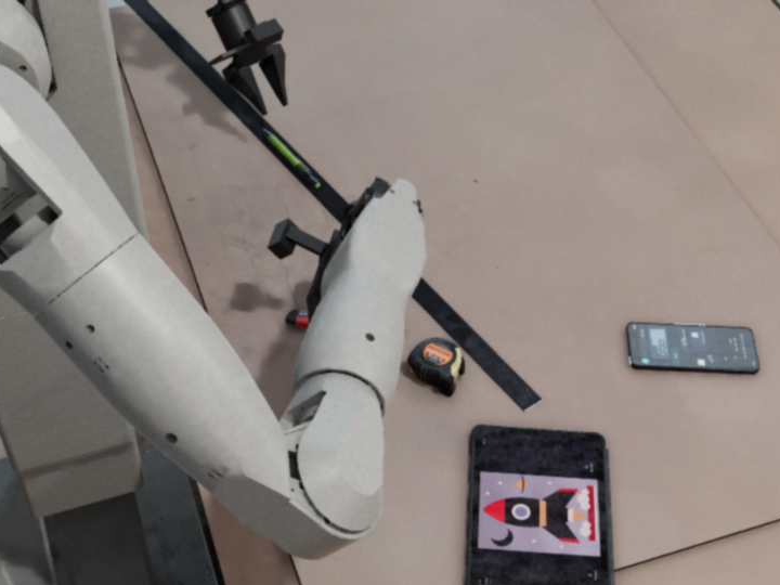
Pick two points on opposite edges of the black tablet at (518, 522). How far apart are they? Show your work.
Actual size ≈ 17.0 cm
Edge pixels: (468, 521), (611, 526)
Size in pixels = √((611 − 468)² + (526 − 521)²) = 143 px
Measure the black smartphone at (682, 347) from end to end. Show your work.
Actual size ≈ 17.5 cm
Edge pixels: (627, 345), (757, 350)
Size in pixels = √((757 − 627)² + (350 − 345)²) = 130 px
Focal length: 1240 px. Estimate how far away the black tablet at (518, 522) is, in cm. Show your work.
Depth = focal length × actual size / size in pixels = 1240 × 17.0 / 143 = 147.4 cm
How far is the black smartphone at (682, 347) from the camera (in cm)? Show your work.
Depth = focal length × actual size / size in pixels = 1240 × 17.5 / 130 = 166.9 cm
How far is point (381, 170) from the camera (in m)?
1.863
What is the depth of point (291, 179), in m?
1.840
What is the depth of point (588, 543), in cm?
145.0
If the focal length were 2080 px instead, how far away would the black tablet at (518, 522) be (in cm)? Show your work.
Depth = focal length × actual size / size in pixels = 2080 × 17.0 / 143 = 247.3 cm
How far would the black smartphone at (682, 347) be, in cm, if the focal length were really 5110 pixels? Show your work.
Depth = focal length × actual size / size in pixels = 5110 × 17.5 / 130 = 687.9 cm
